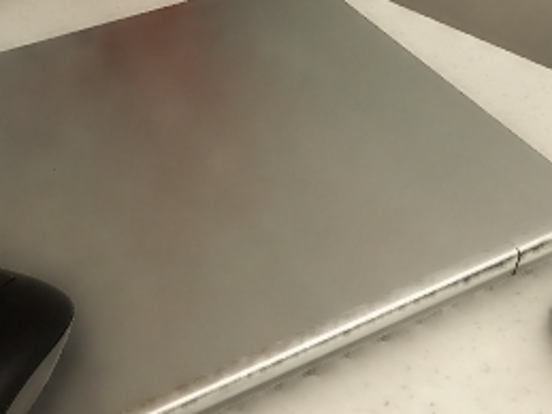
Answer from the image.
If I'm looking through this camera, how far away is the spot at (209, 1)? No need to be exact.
48 cm
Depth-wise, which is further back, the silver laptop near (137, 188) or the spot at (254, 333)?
the silver laptop near (137, 188)
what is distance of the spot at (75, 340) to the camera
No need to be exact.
30 cm
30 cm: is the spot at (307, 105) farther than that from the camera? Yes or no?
yes
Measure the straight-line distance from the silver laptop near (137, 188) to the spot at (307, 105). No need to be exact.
10 cm
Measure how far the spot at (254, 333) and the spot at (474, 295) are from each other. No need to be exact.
10 cm
